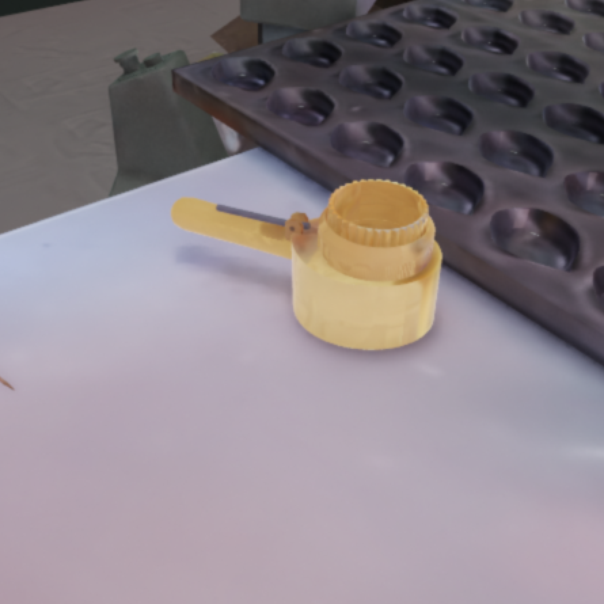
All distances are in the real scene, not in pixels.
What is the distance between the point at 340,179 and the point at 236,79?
257mm

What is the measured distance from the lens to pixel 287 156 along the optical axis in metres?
0.784

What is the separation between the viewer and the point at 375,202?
23.80 inches

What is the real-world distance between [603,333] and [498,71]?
0.435m

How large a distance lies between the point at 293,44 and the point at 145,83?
34.3cm

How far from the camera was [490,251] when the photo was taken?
0.641 m

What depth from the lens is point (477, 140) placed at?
781 millimetres

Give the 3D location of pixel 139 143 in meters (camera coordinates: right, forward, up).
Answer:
(-0.254, 1.298, 0.248)

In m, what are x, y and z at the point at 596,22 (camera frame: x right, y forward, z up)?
(0.374, 1.038, 0.355)

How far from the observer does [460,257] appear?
2.134 feet

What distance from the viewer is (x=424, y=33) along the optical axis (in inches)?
38.93

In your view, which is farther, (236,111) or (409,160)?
(236,111)

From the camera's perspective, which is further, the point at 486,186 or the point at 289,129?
the point at 289,129

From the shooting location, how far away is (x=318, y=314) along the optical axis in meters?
0.587

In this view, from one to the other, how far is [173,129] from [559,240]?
2.440 feet

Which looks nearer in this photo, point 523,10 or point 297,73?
point 297,73

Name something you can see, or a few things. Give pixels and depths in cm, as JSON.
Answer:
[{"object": "dark cake mould tray", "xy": [512, 118], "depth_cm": 81.7}, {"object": "yellow container", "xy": [383, 255], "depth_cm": 54.8}]

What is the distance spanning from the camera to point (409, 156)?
75.4 centimetres
